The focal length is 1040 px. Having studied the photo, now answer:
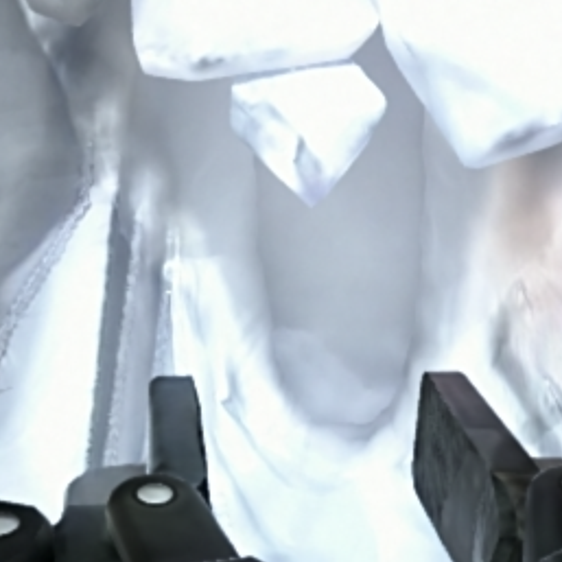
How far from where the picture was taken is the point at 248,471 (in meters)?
0.368

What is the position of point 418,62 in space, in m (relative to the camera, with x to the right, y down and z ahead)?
(0.027, -0.044, 0.219)

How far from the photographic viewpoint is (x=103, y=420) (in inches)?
11.70

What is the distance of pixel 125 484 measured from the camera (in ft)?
0.405

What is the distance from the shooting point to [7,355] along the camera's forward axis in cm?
25.6

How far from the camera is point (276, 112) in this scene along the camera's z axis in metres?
0.246

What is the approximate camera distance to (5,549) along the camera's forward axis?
0.359ft

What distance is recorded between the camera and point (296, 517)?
14.32 inches

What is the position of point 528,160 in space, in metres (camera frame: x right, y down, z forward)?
(0.065, -0.031, 0.289)

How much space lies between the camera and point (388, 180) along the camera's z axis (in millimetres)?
424

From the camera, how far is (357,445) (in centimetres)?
43.3
